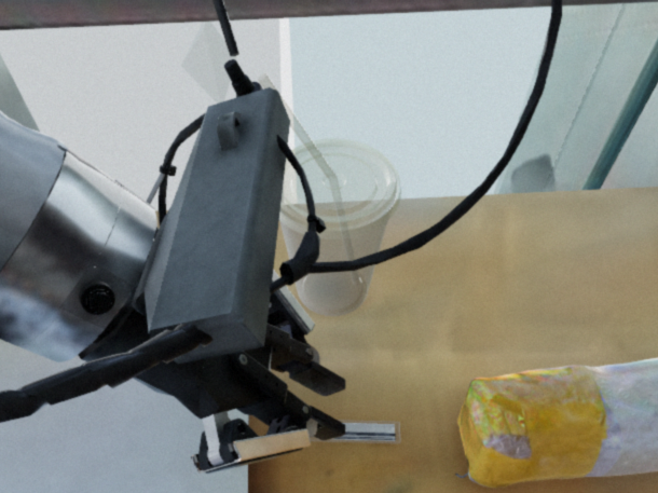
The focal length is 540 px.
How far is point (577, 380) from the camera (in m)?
0.36
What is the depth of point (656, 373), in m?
0.37
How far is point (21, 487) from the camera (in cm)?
36.8
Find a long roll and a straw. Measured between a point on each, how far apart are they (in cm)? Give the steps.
Long roll: pixel (620, 429), depth ≈ 34.4 cm
Straw: pixel (315, 152), depth ≈ 36.9 cm
Offset across the image ≈ 26.6 cm
Depth offset = 36.9 - 34.4 = 2.5 cm
Total distance = sqrt(offset across the image^2 + depth offset^2) = sqrt(26.6^2 + 2.5^2) = 26.7 cm
